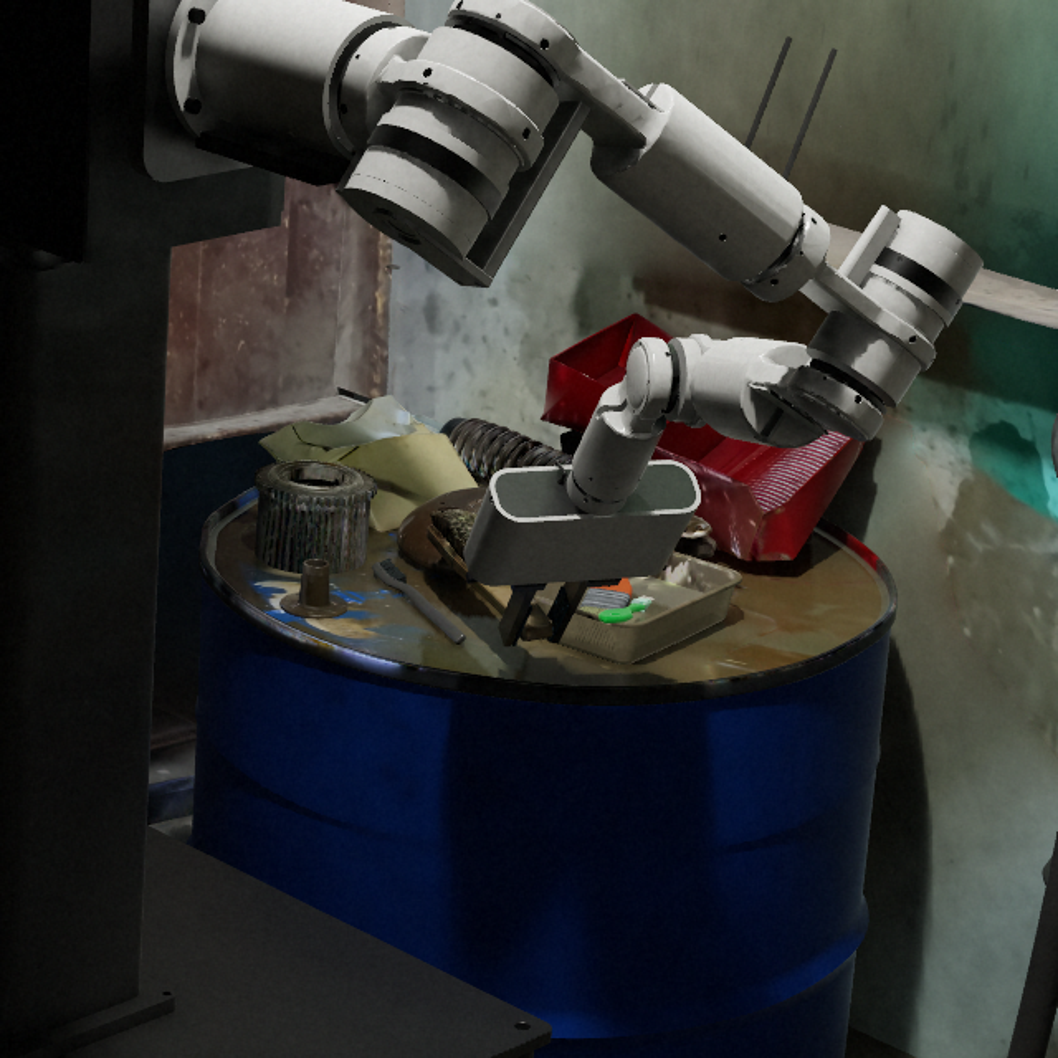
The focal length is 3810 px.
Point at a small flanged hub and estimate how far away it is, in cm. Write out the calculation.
Pixel: (329, 604)
Edges: (281, 607), (328, 585)
Size in the image = √((328 - 281)² + (607 - 585)²) = 52 px
Physical size ≈ 4.2 cm
Distance = focal length · physical size / size in the image = 3810 · 4.2 / 52 = 307.7 cm
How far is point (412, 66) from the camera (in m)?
2.28
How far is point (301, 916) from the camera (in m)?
2.97
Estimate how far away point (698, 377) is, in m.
2.61
